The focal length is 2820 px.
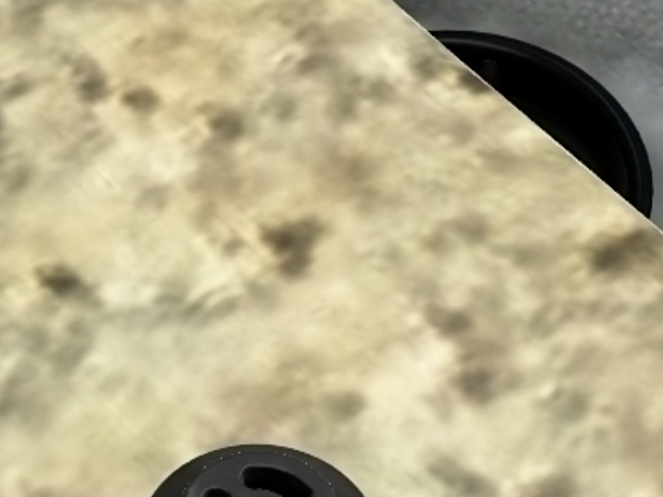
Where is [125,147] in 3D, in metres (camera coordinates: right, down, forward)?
(-0.031, -0.015, 0.419)

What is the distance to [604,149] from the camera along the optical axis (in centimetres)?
61.1

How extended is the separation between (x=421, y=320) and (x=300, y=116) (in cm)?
4.3

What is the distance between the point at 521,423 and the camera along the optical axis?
0.388 metres

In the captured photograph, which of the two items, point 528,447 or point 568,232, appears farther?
point 568,232

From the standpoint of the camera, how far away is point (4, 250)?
1.330 feet

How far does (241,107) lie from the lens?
1.395 feet

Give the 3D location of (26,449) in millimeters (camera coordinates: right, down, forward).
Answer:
(-41, 27, 383)

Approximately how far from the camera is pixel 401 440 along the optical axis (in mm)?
386

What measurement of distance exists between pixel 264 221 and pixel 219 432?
3.9 centimetres

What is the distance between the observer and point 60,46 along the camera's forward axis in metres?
0.432

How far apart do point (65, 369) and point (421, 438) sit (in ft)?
0.165

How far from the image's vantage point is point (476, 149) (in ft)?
1.381

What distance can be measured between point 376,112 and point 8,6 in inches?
2.39

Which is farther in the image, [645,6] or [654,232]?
[645,6]

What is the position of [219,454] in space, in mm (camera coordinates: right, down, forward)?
(-14, 26, 359)

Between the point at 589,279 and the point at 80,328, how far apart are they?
7.3 centimetres

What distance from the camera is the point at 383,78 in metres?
0.430

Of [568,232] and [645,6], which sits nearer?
[568,232]

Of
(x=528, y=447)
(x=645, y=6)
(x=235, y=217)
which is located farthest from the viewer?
(x=645, y=6)

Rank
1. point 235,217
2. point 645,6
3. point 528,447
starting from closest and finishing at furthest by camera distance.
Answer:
point 528,447
point 235,217
point 645,6

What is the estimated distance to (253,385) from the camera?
39.1cm
